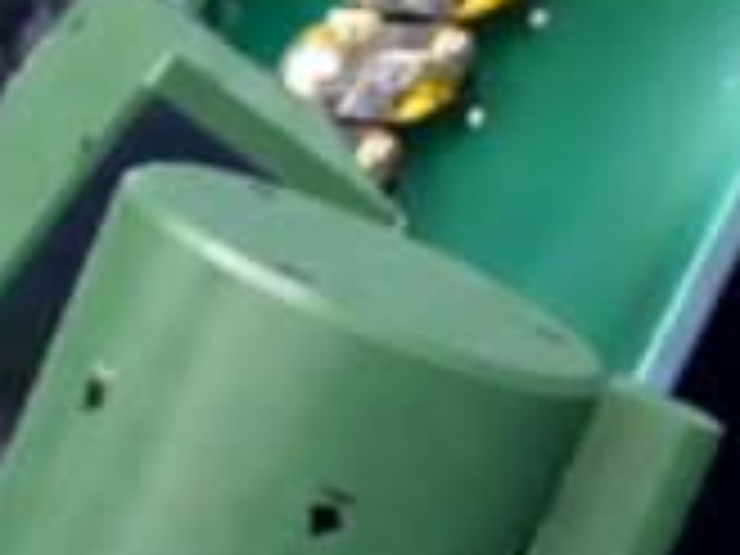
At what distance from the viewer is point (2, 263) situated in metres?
0.486

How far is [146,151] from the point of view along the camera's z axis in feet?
1.589

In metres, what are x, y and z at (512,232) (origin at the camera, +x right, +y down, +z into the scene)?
(0.040, -0.013, 0.977)

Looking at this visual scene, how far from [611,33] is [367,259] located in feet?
2.282

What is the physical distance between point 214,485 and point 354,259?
3.4 cm

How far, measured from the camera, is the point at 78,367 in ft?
1.128

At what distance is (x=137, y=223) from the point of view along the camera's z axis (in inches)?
13.44

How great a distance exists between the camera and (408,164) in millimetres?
1011

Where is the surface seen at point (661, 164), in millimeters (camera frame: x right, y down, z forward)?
(82, -32, 990)

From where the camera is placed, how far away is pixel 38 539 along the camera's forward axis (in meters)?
0.343

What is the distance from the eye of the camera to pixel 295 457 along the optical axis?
0.331m

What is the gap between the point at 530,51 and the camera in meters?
1.046

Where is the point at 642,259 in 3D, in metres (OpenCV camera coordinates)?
(0.074, -0.005, 0.957)

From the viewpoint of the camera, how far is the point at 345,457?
13.05 inches
